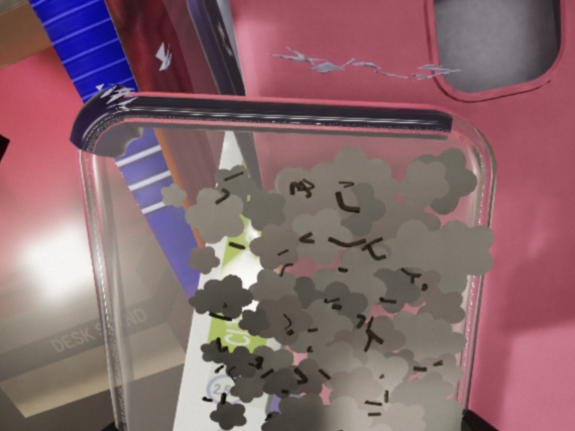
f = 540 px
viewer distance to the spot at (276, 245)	8.7 cm.
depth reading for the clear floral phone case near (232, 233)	8.7 cm.
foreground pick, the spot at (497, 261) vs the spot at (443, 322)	The spot at (443, 322).
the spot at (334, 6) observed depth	10.0 cm.
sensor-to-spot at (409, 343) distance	9.5 cm.
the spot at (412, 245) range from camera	8.8 cm.
